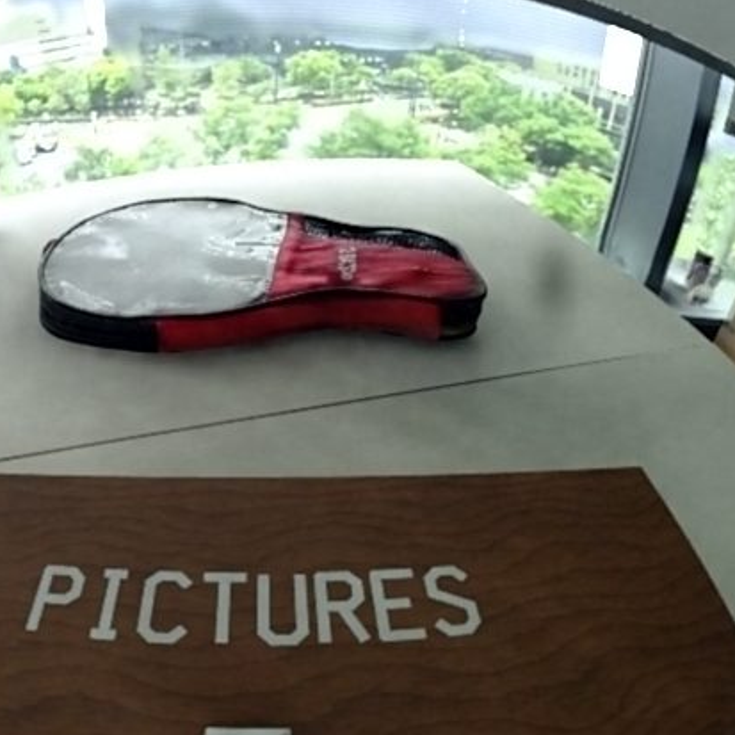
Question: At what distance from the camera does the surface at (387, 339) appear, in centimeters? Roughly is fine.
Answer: Around 28 centimeters.

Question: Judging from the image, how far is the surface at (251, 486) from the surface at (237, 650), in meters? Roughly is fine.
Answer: They're about 0.05 meters apart.

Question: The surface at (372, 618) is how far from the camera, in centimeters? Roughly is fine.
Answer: 11 centimeters.

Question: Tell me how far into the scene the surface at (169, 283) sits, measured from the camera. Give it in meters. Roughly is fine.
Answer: It's 0.27 meters away.

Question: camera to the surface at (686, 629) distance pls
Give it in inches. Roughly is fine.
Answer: 5 inches.

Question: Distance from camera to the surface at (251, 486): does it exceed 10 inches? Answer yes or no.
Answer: No

